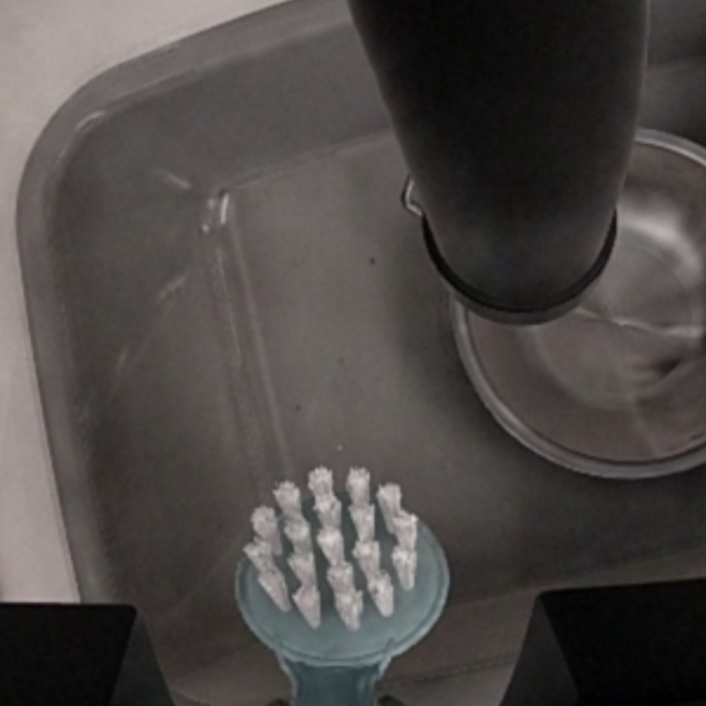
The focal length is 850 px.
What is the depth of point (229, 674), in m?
0.215
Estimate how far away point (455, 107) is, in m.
0.059
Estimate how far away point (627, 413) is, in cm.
24.1
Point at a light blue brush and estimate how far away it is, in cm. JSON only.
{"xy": [302, 577], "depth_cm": 15.1}
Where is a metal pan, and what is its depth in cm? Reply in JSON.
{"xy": [634, 373], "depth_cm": 24.4}
